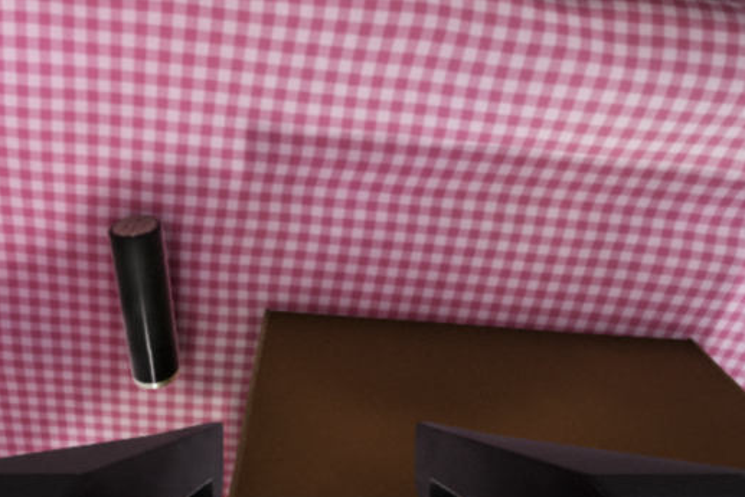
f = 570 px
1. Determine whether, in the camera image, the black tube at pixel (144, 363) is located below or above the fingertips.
above
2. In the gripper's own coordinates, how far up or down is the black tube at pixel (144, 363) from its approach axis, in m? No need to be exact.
down 0.02 metres
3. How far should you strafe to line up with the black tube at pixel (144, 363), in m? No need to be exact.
left 0.07 metres
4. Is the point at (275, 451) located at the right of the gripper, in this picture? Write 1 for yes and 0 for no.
0
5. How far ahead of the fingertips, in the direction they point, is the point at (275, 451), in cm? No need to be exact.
6 centimetres
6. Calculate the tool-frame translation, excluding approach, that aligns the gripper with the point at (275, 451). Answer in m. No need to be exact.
left 0.01 metres, down 0.03 metres
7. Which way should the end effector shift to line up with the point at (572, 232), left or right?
right
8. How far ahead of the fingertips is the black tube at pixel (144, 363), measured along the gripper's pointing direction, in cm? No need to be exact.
11 centimetres
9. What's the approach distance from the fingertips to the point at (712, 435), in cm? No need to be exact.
8 centimetres
